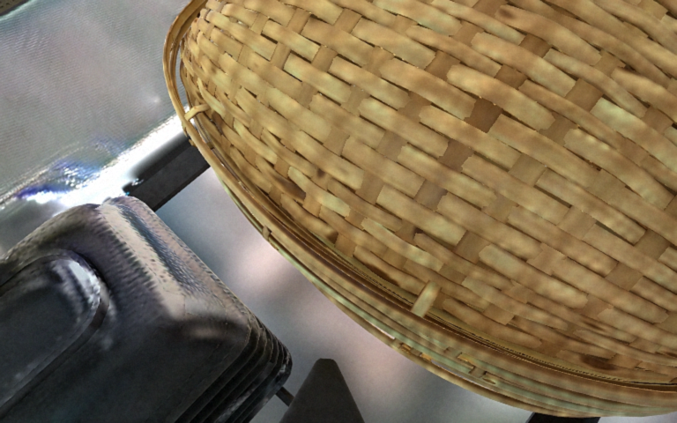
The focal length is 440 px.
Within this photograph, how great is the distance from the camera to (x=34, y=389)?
94 mm

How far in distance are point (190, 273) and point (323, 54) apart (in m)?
0.069

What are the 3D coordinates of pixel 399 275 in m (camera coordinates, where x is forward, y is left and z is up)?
(0.089, -0.012, -0.013)

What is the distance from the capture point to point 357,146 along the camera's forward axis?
0.086 metres

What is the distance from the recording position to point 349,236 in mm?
92

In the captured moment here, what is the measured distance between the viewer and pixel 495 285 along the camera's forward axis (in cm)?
8.1

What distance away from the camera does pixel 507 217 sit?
0.252ft

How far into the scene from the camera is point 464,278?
0.083 m

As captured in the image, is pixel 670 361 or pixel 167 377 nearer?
pixel 670 361

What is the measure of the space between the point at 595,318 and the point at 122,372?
9.7 centimetres

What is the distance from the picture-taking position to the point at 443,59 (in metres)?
0.080

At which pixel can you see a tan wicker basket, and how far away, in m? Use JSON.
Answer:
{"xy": [317, 115], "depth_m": 0.091}

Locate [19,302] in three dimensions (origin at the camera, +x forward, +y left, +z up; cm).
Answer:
(10.4, 7.5, -2.2)

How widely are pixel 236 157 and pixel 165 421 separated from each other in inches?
2.65

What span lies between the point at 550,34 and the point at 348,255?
57 millimetres

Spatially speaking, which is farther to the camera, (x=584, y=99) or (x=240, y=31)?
(x=240, y=31)

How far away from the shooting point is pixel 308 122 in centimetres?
9.2

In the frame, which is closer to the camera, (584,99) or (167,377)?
(584,99)
